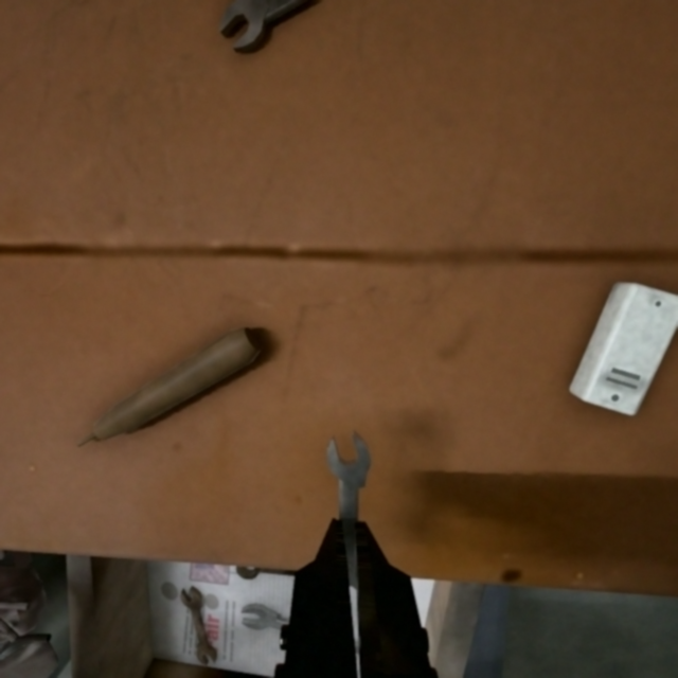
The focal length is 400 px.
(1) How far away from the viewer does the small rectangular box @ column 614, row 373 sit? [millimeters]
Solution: About 153mm
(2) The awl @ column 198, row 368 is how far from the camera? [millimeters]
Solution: About 163mm
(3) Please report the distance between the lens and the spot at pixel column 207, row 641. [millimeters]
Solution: About 363mm
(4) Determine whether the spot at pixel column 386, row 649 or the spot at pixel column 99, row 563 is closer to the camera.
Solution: The spot at pixel column 386, row 649
